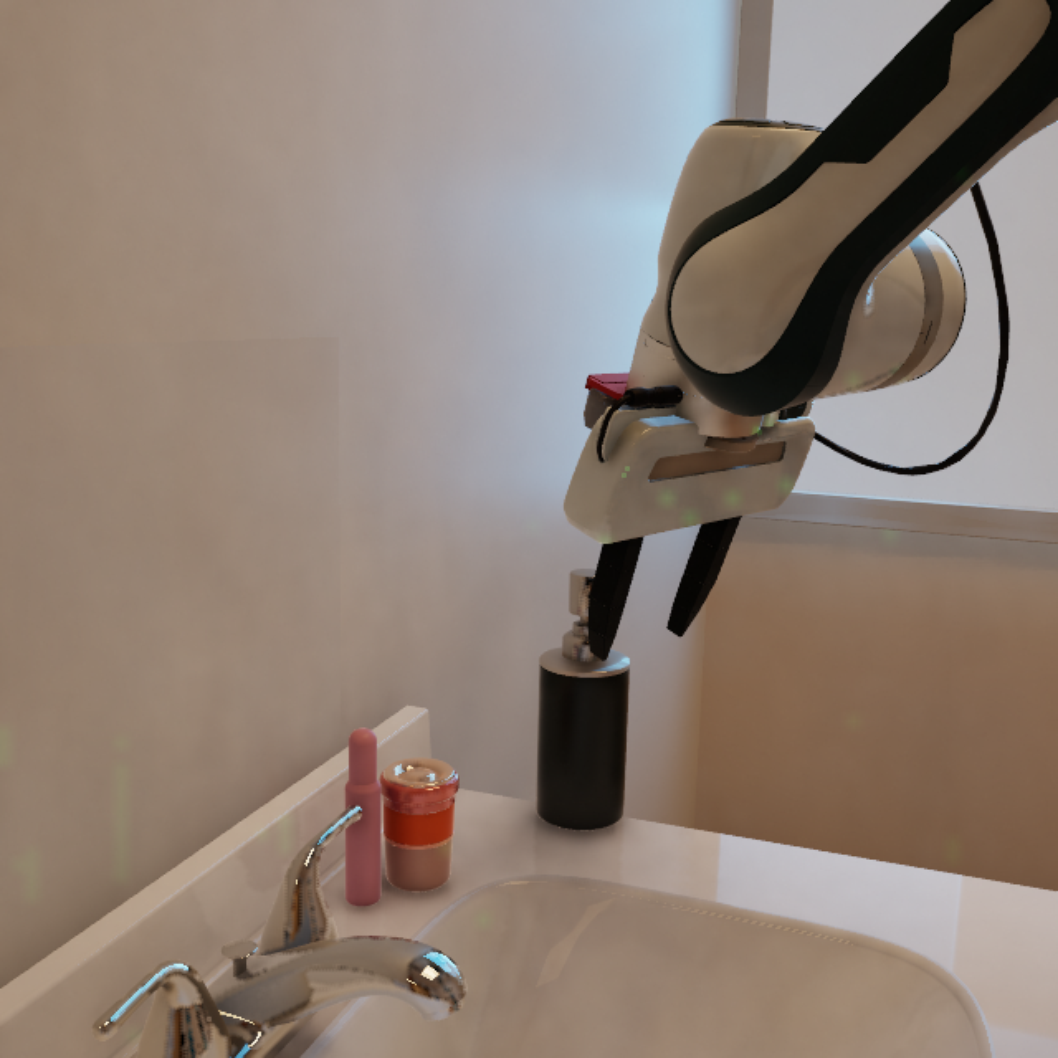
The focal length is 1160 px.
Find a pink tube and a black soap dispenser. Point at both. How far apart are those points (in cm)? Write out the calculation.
Pink tube: pixel (359, 895), depth ≈ 70.4 cm
Black soap dispenser: pixel (566, 723), depth ≈ 80.3 cm
Difference in the image plane ≈ 15.6 cm
Depth difference = 80.3 - 70.4 = 9.9 cm
Distance = sqrt(difference in the image plane^2 + depth difference^2) = sqrt(15.6^2 + 9.9^2) = 18.5 cm
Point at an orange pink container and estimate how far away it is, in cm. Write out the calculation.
Pixel: (427, 837)
Edges: (385, 848), (452, 848)
Apparent size = 452 - 385 = 67 px
Actual size ≈ 4.2 cm
Depth = focal length * actual size / apparent size = 1160 * 4.2 / 67 = 72.7 cm
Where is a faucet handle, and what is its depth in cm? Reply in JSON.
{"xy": [176, 982], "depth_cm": 51.4}
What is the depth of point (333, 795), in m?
0.75
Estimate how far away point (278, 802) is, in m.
0.71
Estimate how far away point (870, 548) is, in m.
1.95
